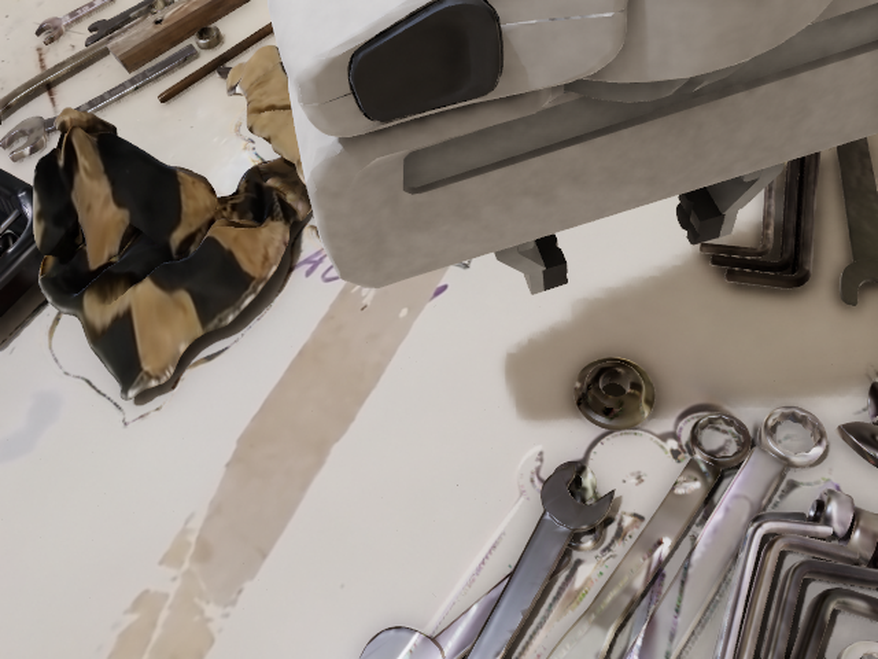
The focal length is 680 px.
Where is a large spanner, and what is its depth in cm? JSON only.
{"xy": [593, 622], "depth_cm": 28.0}
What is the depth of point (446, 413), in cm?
34.8
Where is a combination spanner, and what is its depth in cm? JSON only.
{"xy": [755, 493], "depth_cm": 29.3}
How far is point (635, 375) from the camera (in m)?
0.33
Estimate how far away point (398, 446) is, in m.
0.34
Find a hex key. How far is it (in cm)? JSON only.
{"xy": [731, 250], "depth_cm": 35.8}
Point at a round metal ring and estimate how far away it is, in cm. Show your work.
Position in the image: (627, 413)
Opposite edges: (573, 394), (655, 394)
Size in pixels = 655 - 573 = 82 px
Physical size ≈ 3.9 cm
Distance from the camera = focal length × physical size / size in pixels = 680 × 3.9 / 82 = 32.3 cm
